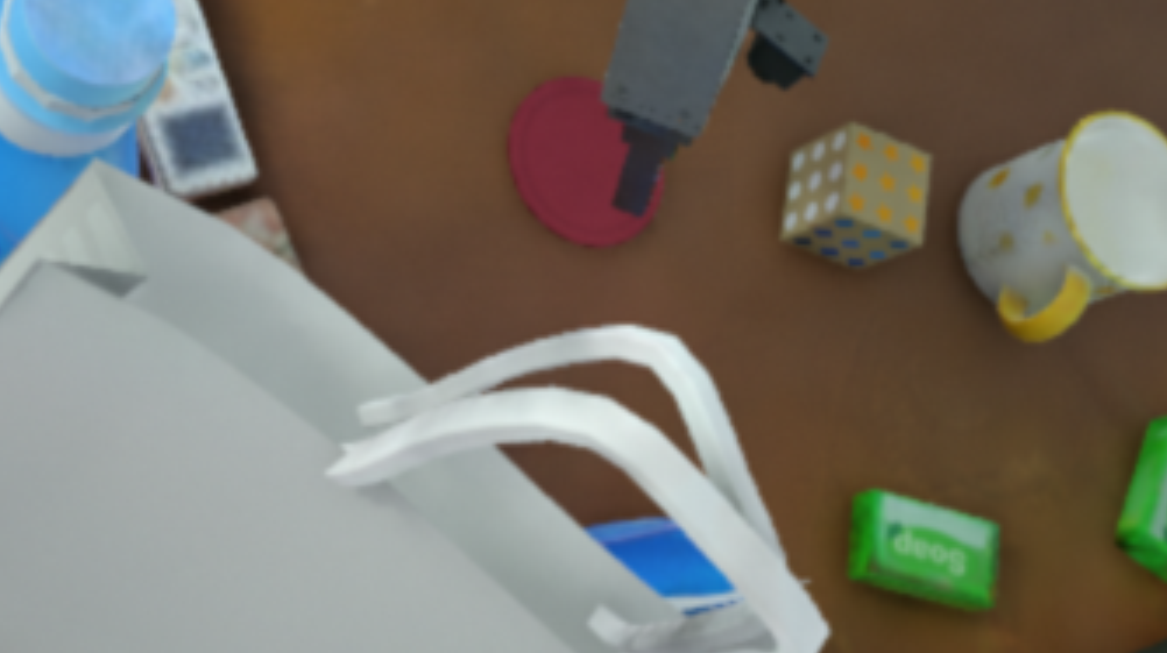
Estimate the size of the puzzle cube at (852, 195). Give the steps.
Actual size ≈ 7.2 cm
Edge pixels: (786, 187), (925, 204)
Size in pixels = √((925 - 786)² + (204 - 187)²) = 140 px
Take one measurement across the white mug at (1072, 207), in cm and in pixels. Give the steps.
Actual size ≈ 8.7 cm
Edge pixels: (1042, 146), (1115, 292)
Size in pixels = √((1115 - 1042)² + (292 - 146)²) = 163 px
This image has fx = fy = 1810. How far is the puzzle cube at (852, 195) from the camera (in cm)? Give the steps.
Depth = focal length × actual size / size in pixels = 1810 × 7.2 / 140 = 93.1 cm
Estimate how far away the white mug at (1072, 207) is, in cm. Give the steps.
Depth = focal length × actual size / size in pixels = 1810 × 8.7 / 163 = 96.6 cm
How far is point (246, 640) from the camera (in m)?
0.556
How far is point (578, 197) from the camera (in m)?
0.908
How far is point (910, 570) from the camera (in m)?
0.915
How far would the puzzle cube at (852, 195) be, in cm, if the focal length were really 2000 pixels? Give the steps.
Depth = focal length × actual size / size in pixels = 2000 × 7.2 / 140 = 102.9 cm
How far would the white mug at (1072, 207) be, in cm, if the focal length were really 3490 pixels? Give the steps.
Depth = focal length × actual size / size in pixels = 3490 × 8.7 / 163 = 186.3 cm
